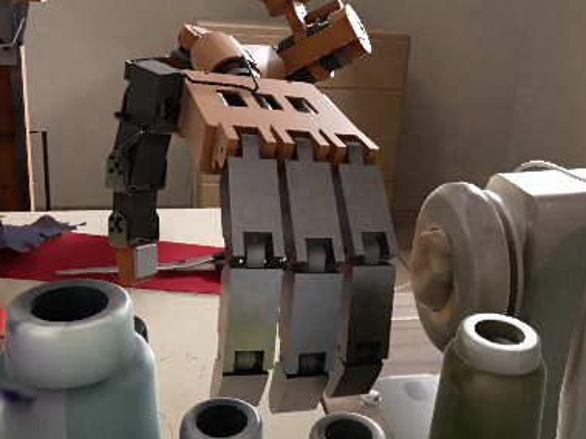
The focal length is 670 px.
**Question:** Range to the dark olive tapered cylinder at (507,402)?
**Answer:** 35.1 cm

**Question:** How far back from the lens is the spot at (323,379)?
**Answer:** 42.1 cm

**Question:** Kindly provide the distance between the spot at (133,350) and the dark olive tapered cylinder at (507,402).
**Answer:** 20.0 cm

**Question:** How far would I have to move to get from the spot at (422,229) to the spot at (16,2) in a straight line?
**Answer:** 90.4 cm

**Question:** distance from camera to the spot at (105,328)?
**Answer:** 24.3 cm

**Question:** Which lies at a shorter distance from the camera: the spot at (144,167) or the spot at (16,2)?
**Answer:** the spot at (144,167)

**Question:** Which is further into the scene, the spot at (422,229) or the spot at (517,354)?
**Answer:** the spot at (422,229)

